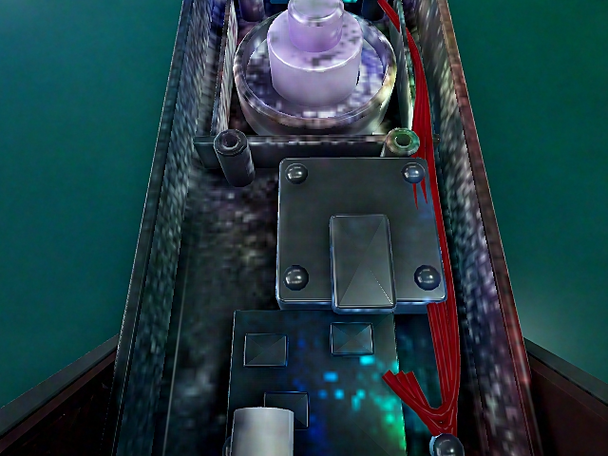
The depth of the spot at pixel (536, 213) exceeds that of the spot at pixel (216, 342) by 5 cm.
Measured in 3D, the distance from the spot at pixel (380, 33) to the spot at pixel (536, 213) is 8 cm.
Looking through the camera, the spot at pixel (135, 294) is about 7 cm away.
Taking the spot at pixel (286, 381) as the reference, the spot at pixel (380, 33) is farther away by 3 cm.
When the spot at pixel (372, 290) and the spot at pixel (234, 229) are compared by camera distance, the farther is the spot at pixel (234, 229).
